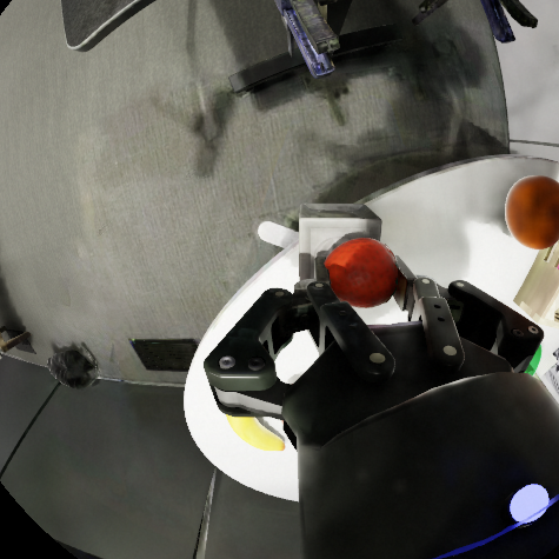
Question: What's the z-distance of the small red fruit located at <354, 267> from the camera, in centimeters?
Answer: 13.8 cm

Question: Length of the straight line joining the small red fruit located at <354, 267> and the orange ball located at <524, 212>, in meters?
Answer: 0.168 m

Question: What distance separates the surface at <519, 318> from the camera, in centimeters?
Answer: 8.2 cm

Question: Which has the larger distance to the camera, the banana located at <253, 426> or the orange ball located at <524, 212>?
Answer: the banana

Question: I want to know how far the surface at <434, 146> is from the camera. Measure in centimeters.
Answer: 77.9 cm

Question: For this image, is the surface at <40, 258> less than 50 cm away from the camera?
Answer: no

